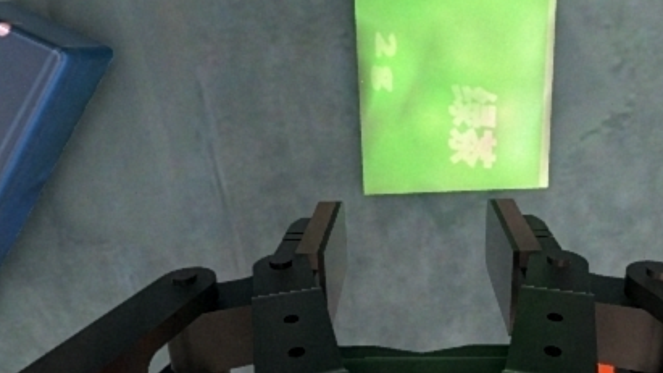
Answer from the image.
Q: how far do my fingers have to go to hit the green packet located at (441, 110), each way
A: right: 0.013 m / up: 0.017 m / forward: 0.101 m
Q: Q: lateral offset of the dark blue box located at (39, 175) from the end effector's fingertips.
[1] right: 0.169 m [2] left: 0.169 m
A: [2]
Q: Give the distance from the end effector fingertips to pixel (255, 20).
[1] 0.047 m [2] 0.082 m [3] 0.241 m [4] 0.140 m
A: [4]
Q: If the hand keeps moving straight where it points, how far until the fingertips are level with the dark blue box located at (39, 175)?
[1] 0.093 m [2] 0.054 m
A: [1]
